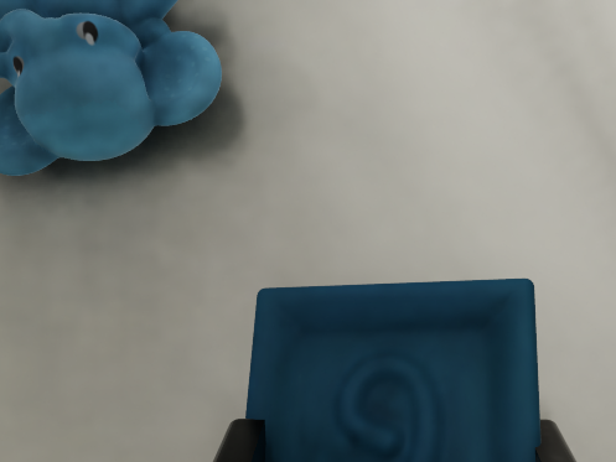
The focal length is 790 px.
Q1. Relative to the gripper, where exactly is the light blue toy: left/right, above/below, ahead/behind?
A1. 8.1 cm left, 7.9 cm up, 9.2 cm forward

